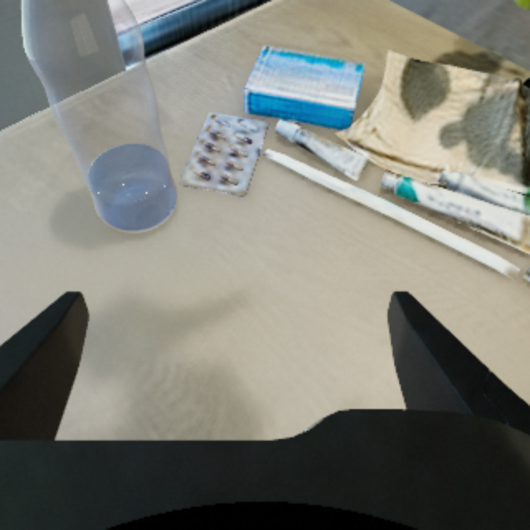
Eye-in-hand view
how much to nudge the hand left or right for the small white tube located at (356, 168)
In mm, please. 92 millimetres right
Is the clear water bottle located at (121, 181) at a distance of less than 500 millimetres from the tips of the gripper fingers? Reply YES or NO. YES
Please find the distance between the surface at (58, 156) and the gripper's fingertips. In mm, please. approximately 355 millimetres
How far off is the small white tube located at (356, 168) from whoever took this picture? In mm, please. approximately 412 millimetres
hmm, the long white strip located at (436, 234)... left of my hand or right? right
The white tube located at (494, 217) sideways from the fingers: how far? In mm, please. 195 millimetres right
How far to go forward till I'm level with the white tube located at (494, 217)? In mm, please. approximately 217 millimetres
